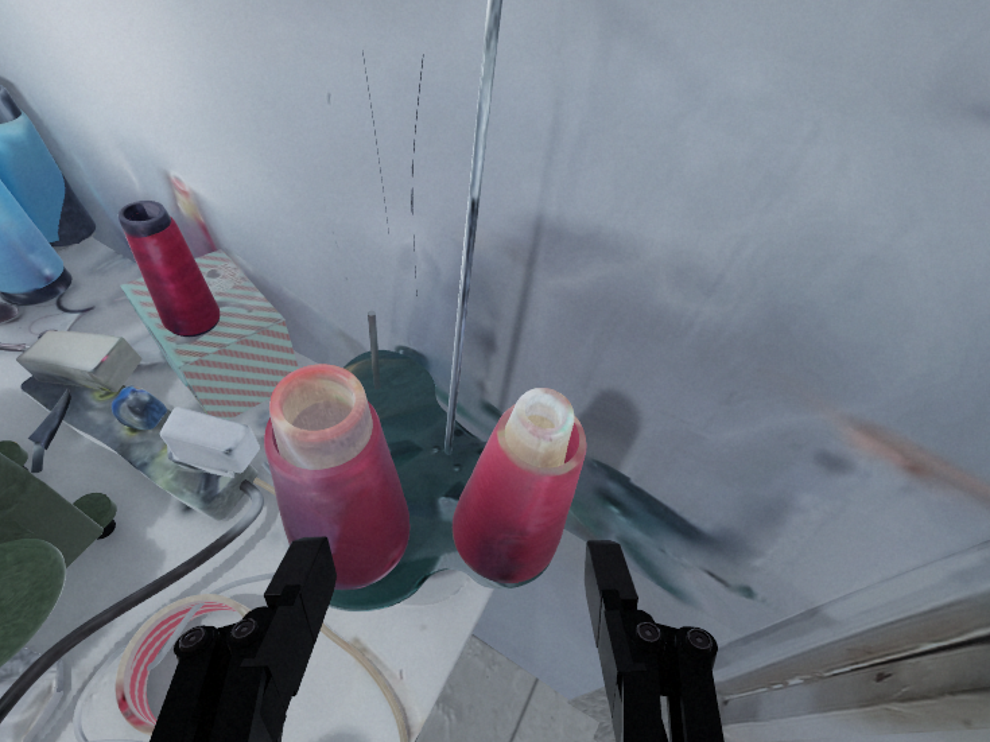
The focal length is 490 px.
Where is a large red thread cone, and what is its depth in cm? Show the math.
Location: (503, 519)
Opposite edges: (477, 462), (569, 508)
Span in pixels = √((569 - 477)² + (508 - 462)²) = 103 px
True span ≈ 5.9 cm
Depth = focal length · true span / span in pixels = 490 · 5.9 / 103 = 28.1 cm
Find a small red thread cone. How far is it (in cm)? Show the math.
Location: (162, 248)
Opposite edges: (134, 202), (200, 335)
Span in pixels = √((200 - 134)² + (335 - 202)²) = 148 px
True span ≈ 11.7 cm
Depth = focal length · true span / span in pixels = 490 · 11.7 / 148 = 38.7 cm
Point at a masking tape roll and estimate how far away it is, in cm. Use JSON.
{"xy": [129, 682], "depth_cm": 34.1}
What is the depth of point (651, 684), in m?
0.092
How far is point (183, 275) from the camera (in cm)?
40.4
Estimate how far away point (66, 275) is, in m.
0.594
